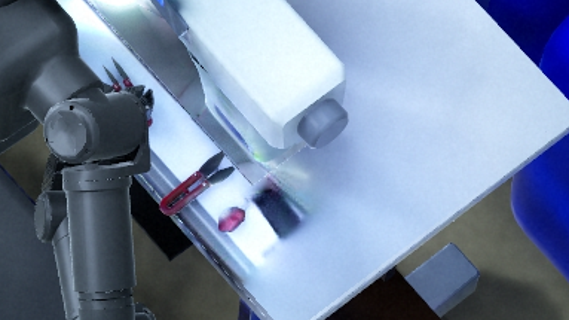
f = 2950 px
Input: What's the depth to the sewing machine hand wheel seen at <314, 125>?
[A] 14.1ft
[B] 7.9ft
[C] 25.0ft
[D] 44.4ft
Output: A
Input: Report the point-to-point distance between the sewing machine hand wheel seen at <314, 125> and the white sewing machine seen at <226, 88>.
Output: 0.5ft
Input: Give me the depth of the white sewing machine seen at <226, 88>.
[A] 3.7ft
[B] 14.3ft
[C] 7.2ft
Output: B
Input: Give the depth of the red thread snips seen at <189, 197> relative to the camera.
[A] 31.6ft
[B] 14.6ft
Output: B
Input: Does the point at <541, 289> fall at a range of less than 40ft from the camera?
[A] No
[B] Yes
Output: B
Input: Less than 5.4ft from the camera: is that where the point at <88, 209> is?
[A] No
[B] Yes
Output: A
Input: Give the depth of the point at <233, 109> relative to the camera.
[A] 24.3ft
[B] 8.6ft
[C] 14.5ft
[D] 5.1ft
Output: C
